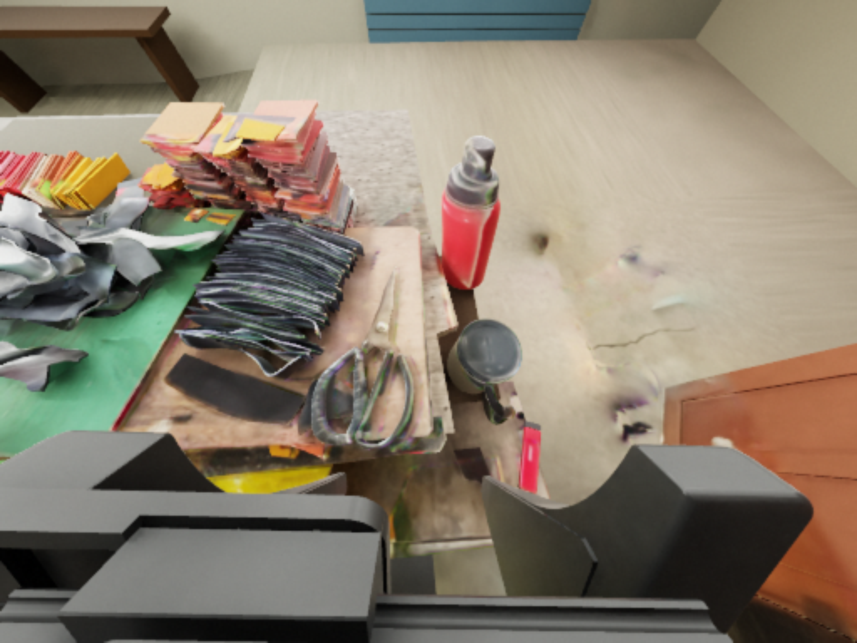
By how much should the gripper move forward to bring its tips level with the red water bottle at (x=476, y=233)? Report lengths in metres. Roughly is fine.
Answer:
approximately 0.30 m
What two moves in the plane perpendicular to the gripper's axis would put the TCP in line with the red water bottle at (x=476, y=233)? Report lengths in metres. Roughly is fine.
Answer:
right by 0.08 m, up by 0.12 m
To center the gripper on the brown work board at (x=189, y=432), go left or right?
Answer:
left
